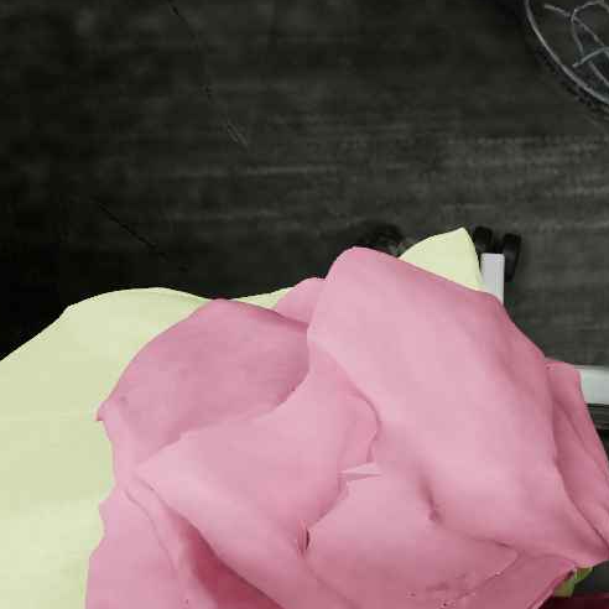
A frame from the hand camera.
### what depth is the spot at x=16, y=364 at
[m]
0.29 m

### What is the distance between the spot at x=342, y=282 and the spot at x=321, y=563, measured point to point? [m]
0.05 m

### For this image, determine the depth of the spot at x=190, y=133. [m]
1.26 m

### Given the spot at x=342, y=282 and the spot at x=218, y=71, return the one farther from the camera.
The spot at x=218, y=71

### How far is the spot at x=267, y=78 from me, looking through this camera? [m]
1.25 m

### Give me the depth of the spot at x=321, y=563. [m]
0.14 m

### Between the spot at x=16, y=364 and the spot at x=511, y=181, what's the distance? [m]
1.02 m

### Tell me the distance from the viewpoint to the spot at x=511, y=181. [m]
1.23 m

